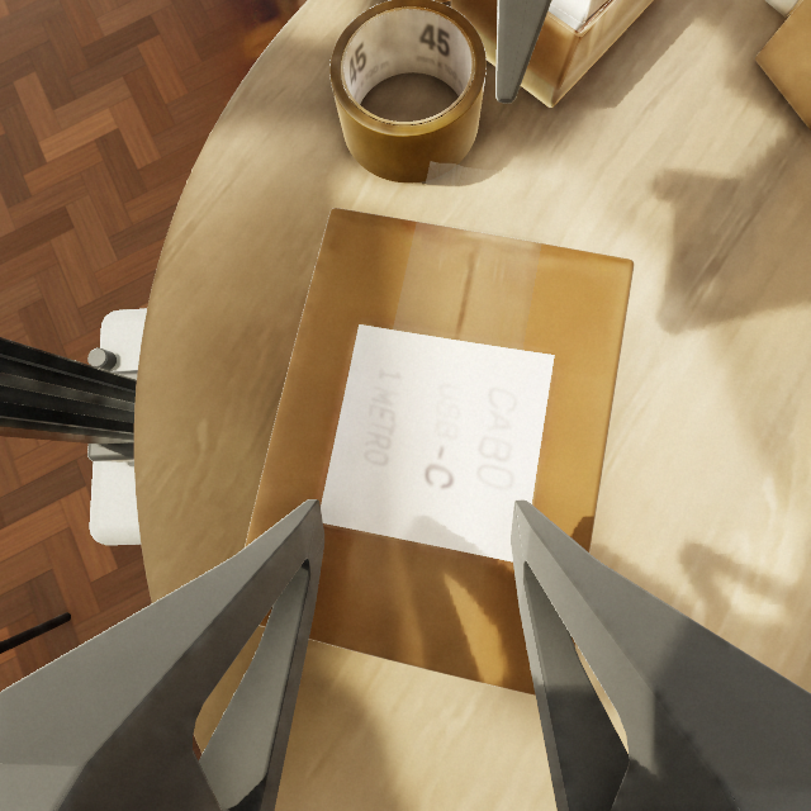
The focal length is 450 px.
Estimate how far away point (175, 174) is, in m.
1.170
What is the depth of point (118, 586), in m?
1.025
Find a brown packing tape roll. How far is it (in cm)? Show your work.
Location: (357, 58)
Opposite edges: (333, 91), (482, 91)
Span in the image = 482 - 333 = 149 px
Actual span ~ 8.8 cm
Depth = focal length * actual span / span in the image = 450 * 8.8 / 149 = 26.6 cm
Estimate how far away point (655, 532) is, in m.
0.264
